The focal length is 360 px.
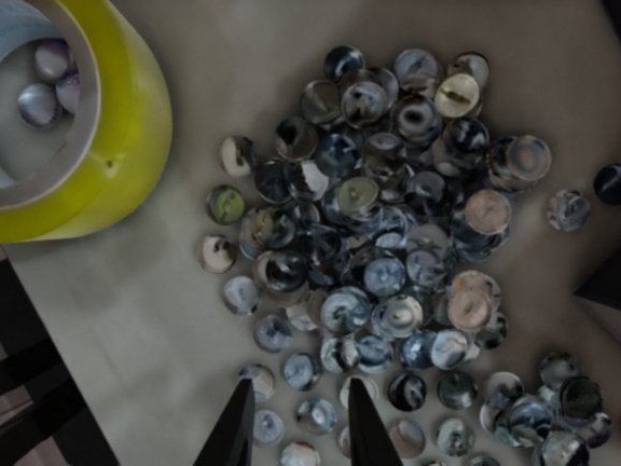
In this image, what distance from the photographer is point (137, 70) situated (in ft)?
0.474

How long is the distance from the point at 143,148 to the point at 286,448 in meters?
0.163

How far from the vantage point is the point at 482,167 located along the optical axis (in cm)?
17.1

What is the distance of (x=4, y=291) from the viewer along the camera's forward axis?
92.6 centimetres

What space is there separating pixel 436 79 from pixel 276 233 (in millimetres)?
105

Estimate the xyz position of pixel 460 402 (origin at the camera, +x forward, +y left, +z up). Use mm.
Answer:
(187, -77, -87)

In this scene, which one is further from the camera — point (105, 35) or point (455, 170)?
point (455, 170)

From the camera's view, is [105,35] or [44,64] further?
[44,64]

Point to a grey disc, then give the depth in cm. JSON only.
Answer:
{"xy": [422, 112], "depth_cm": 16.7}

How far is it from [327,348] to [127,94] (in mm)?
144

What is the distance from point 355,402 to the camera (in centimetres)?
9.9

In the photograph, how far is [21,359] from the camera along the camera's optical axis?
597mm

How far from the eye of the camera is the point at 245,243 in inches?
7.26

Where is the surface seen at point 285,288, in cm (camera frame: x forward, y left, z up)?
(17.4, 1.2, -2.6)

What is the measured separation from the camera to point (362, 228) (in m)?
0.170

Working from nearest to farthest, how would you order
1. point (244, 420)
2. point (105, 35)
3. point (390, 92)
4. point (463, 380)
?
point (244, 420)
point (105, 35)
point (390, 92)
point (463, 380)

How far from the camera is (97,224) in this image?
0.174 m

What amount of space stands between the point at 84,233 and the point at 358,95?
0.147 metres

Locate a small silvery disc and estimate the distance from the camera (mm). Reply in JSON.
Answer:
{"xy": [44, 105], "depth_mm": 179}
